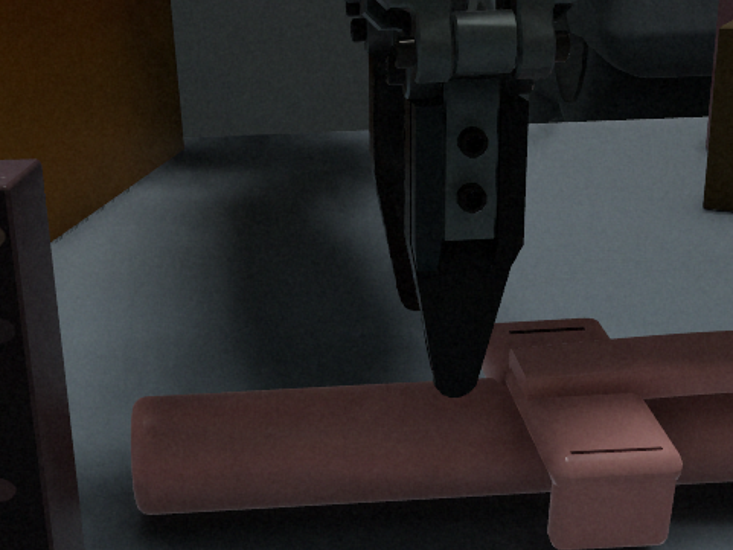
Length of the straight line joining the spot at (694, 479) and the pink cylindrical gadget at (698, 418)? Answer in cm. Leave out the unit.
1.6

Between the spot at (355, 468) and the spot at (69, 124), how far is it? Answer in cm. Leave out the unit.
30.9

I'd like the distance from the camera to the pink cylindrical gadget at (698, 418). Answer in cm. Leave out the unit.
27.4

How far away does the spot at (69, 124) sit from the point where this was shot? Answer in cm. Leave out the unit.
52.8

